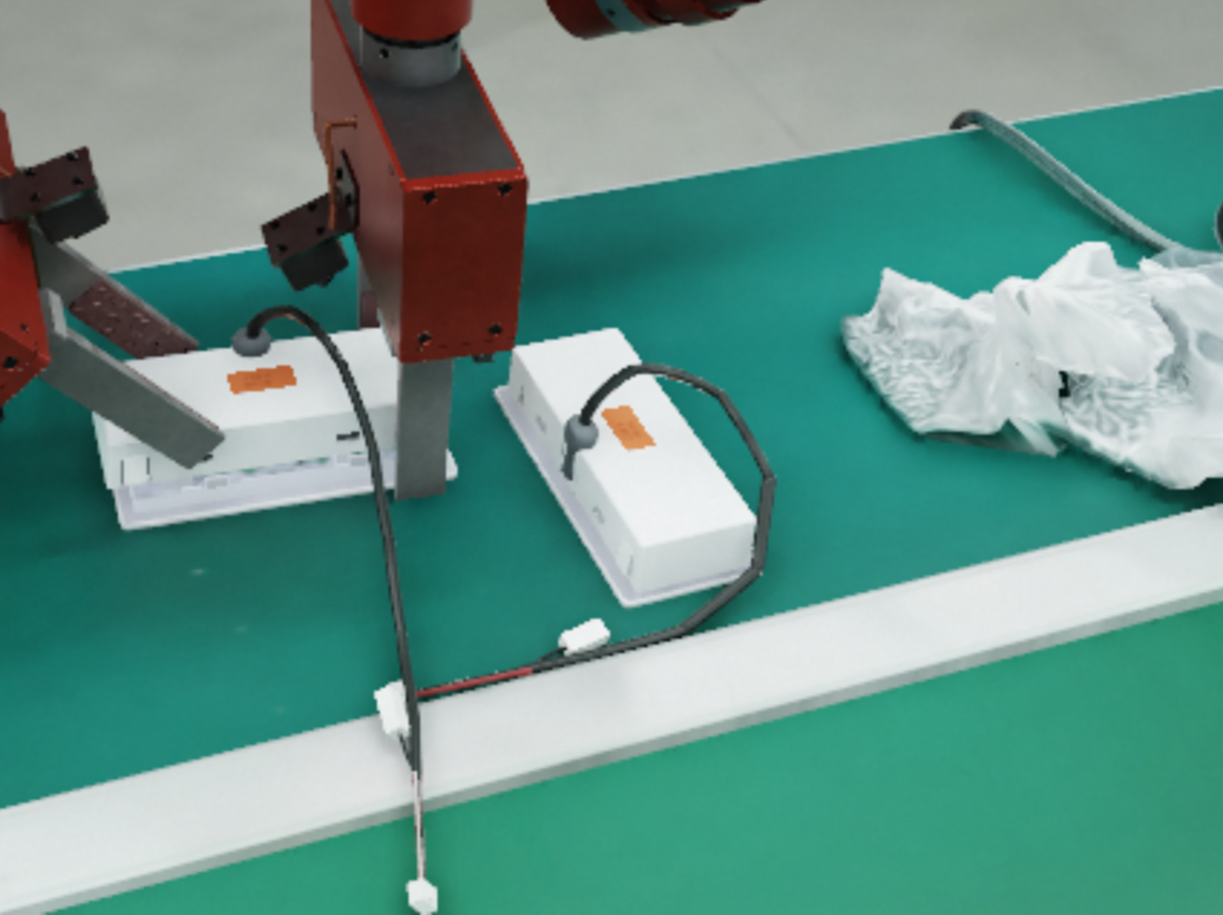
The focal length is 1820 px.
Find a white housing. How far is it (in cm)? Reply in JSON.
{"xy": [614, 470], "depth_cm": 72.2}
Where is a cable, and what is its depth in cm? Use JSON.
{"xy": [392, 706], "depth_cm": 63.8}
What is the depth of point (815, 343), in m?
0.840
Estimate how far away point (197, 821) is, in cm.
61.1
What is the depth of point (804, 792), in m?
0.644
